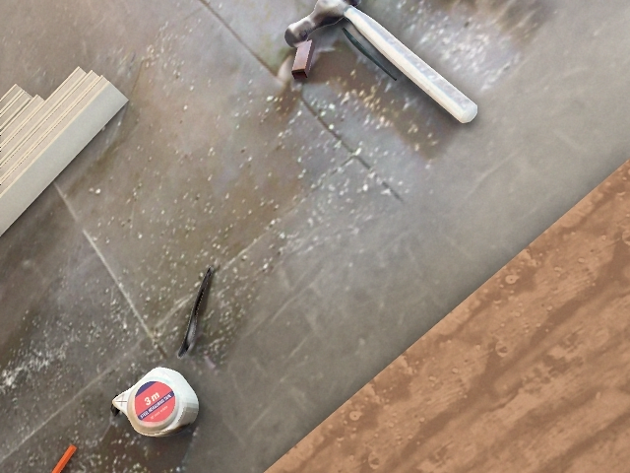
Estimate the camera's range to the hammer near column 334, row 9. Don't use digits.
Sixty-seven centimetres

Distance of the small reddish-brown block near column 307, row 47 from the lens? Don't use digits.
Sixty-seven centimetres

Report the depth value at pixel column 509, row 375. Don't use digits.
Fifty centimetres

From the camera, how far is pixel column 58, row 135? Don't use digits.
Seventy centimetres

If I'm looking through this camera, how far away is pixel column 449, row 398? Don't use digits.
Fifty centimetres

What distance separates pixel column 23, row 183 from the camera? Don't use digits.
Seventy centimetres

How far does pixel column 346, row 454 lie from the point of view of this shot? Don't use digits.
Fifty-one centimetres

Could you estimate how far pixel column 409, row 382 is from the camera? Don't use digits.
Fifty-two centimetres

